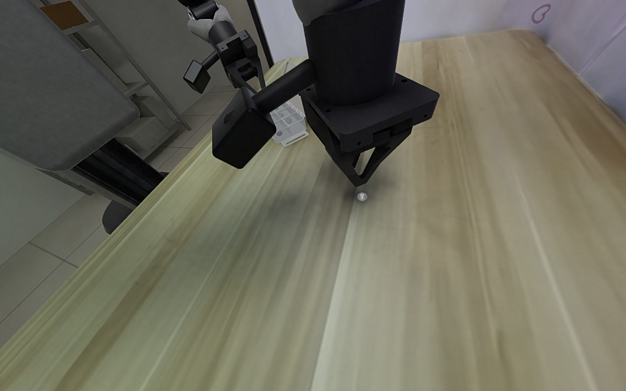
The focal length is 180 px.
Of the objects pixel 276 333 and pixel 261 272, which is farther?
pixel 261 272

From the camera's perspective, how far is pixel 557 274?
14.7 centimetres

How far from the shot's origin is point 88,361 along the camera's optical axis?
17.7 centimetres

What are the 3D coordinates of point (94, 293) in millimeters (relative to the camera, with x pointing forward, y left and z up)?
(220, 266, -119)

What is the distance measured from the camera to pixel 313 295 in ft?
0.564

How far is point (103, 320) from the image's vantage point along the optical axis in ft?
0.650

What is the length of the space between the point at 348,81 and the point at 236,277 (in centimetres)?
20.9

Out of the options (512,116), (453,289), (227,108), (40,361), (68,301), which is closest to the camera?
(227,108)

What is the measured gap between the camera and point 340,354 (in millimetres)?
144

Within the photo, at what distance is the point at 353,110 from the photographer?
0.115m

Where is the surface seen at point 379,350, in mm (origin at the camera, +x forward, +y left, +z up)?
(141, -52, -120)

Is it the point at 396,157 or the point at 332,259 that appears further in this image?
the point at 396,157

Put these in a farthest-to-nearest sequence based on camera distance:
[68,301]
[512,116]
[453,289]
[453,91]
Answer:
[453,91] → [512,116] → [68,301] → [453,289]

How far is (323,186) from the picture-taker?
24.9cm

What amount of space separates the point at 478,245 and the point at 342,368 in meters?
0.160

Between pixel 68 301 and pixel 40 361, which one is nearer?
pixel 40 361

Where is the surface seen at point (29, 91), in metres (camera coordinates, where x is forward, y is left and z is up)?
(0.237, 0.371, 0.136)

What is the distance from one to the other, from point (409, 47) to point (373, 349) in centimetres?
62.1

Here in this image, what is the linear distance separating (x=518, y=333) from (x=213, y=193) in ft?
1.169

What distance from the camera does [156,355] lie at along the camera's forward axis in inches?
6.63

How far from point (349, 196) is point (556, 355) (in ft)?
0.631

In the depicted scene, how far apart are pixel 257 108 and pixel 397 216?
0.175 meters

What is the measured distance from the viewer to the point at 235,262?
0.682ft
